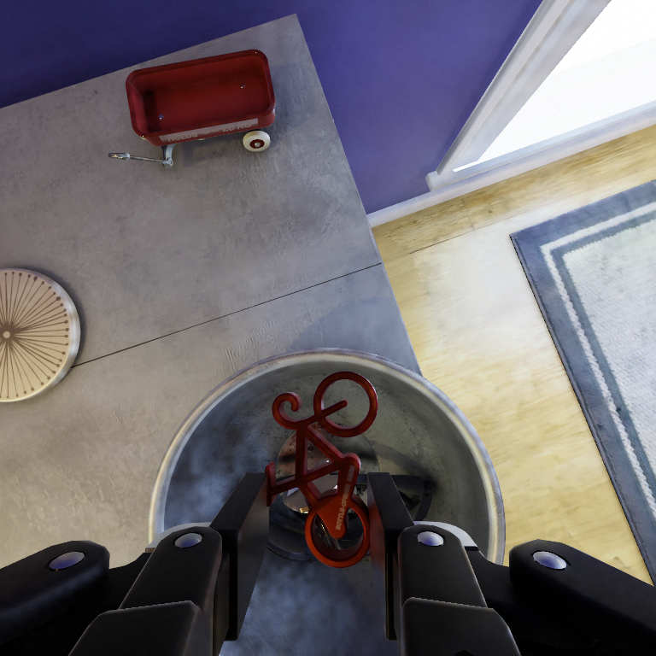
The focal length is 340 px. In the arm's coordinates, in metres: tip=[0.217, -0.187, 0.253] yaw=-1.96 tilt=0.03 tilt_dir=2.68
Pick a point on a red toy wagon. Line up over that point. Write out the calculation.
Red toy wagon: pixel (178, 113)
Going straight down, the gripper lands at: (324, 410)
Gap right in the picture: about -0.108 m
Gap up in the picture: about 0.222 m
Picture right, in the arm's axes = (cos(yaw), sin(yaw)) = (cos(-1.96), sin(-1.96)) = (-0.379, -0.925)
Picture up, in the arm's axes = (-sin(yaw), cos(yaw)) = (0.925, -0.379)
Move = gap right * picture right + gap up * picture up = -0.108 * (-0.379, -0.925) + 0.222 * (0.925, -0.379) = (0.246, 0.016) m
Goal = tip + move = (0.217, -0.187) + (0.246, 0.016) = (0.463, -0.171) m
Distance to move = sqrt(0.246^2 + 0.016^2) = 0.247 m
Lined up already (within 0.02 m)? 0.247 >= 0.02, so no
